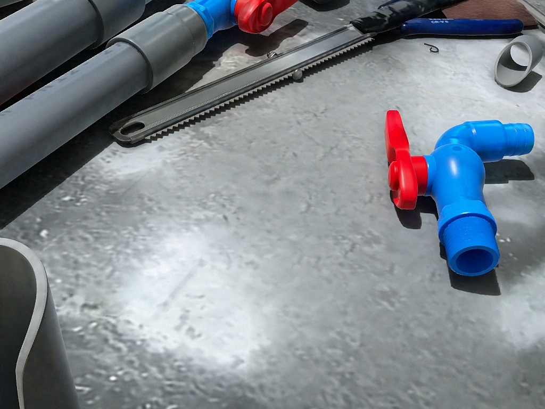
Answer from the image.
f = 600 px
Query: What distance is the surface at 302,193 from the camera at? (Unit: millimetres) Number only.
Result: 287
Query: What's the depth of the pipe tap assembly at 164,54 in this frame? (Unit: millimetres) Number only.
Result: 318
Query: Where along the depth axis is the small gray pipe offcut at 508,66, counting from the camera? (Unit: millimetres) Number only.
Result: 390
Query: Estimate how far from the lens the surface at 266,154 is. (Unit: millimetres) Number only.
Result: 306
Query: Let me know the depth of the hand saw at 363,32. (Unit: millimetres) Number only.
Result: 392
